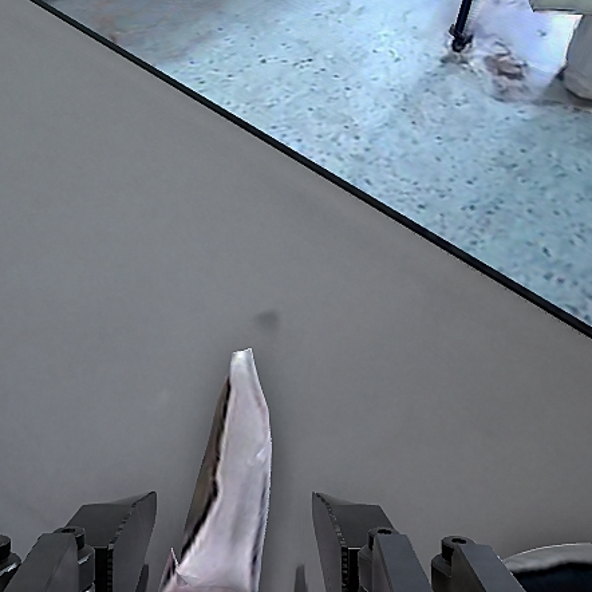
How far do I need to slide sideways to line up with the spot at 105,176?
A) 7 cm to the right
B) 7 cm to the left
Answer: B) 7 cm to the left
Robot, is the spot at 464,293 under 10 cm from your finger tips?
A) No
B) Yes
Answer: A) No
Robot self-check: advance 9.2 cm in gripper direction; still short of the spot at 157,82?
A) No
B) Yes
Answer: B) Yes
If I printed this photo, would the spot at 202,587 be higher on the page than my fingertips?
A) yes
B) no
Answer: B) no
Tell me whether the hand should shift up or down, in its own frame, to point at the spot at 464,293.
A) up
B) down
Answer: A) up
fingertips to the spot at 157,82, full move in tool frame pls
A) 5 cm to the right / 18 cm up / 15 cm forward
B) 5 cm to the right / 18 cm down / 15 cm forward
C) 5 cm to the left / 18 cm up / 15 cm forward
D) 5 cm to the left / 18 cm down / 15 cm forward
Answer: C) 5 cm to the left / 18 cm up / 15 cm forward
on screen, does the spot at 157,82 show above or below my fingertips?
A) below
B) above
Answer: B) above
